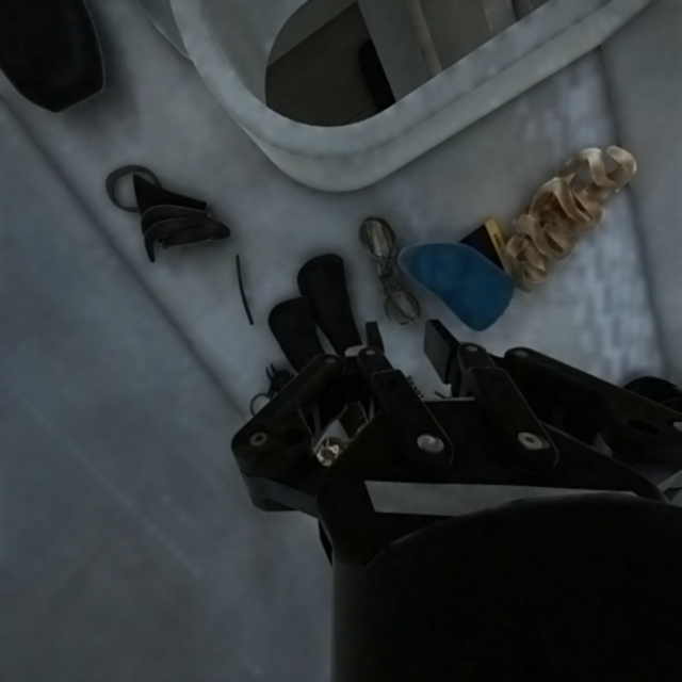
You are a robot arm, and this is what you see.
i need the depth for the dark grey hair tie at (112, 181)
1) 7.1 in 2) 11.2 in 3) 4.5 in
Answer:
1) 7.1 in
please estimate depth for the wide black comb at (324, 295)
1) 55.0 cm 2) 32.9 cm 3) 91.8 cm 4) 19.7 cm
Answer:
4) 19.7 cm
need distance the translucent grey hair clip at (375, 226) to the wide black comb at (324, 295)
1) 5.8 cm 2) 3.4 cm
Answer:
1) 5.8 cm
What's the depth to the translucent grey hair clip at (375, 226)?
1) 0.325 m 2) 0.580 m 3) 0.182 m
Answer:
3) 0.182 m
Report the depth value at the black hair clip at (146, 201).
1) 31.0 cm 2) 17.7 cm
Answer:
2) 17.7 cm
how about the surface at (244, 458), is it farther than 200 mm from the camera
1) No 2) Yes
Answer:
1) No
